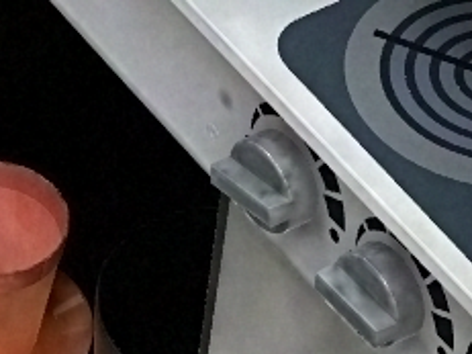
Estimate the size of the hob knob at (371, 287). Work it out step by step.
Physical size: about 4.2 cm
Opposite edges: (340, 256), (417, 333)
Apparent size = sqrt((417 - 340)^2 + (333 - 256)^2) = 109 px
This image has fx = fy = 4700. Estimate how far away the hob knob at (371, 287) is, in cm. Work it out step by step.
Distance = focal length * physical size / apparent size = 4700 * 4.2 / 109 = 181.1 cm
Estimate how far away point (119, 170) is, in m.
2.381
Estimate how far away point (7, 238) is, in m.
2.292
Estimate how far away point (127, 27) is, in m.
1.919
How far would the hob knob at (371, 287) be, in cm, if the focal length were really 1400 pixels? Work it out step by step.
Distance = focal length * physical size / apparent size = 1400 * 4.2 / 109 = 53.9 cm
